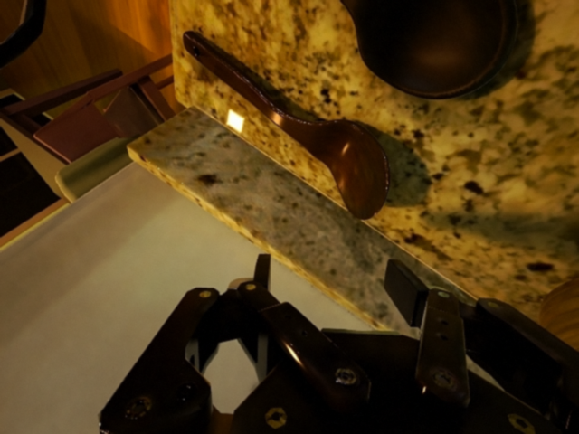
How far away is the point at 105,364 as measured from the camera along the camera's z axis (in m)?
0.187

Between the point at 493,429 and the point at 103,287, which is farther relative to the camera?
the point at 103,287

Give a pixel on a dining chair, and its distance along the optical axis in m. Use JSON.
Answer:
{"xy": [127, 121], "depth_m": 1.143}

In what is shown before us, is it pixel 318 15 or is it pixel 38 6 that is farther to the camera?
pixel 318 15

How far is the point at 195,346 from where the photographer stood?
3.41 inches

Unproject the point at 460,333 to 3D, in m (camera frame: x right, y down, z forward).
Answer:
(0.057, 0.038, 0.084)

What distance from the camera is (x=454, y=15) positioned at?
0.478 feet

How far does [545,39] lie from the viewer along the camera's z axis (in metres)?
0.141

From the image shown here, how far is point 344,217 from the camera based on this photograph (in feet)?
0.985

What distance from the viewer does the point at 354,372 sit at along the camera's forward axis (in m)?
0.067

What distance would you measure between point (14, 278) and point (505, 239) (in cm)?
41.2

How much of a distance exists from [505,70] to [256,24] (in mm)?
183

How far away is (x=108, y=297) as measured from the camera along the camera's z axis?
20.7 centimetres

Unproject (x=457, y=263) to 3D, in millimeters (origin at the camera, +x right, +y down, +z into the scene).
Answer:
(186, 52, 282)

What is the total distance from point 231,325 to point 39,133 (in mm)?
999

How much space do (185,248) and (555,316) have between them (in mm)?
340

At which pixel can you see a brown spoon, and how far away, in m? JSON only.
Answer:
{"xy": [327, 139], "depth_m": 0.238}

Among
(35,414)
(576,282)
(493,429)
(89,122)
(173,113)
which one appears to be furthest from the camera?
(173,113)

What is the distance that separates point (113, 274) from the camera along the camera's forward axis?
0.216 m
